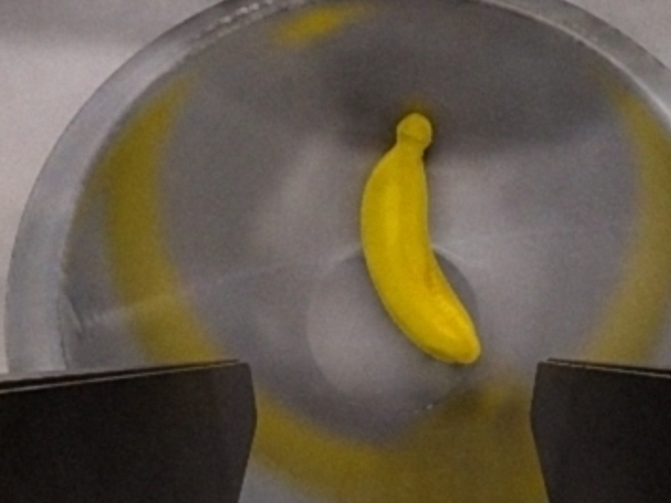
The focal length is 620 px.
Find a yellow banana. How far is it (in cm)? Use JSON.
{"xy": [401, 248], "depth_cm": 17.5}
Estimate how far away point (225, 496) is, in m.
0.07
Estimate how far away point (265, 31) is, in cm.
16.5
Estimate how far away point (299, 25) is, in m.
0.17
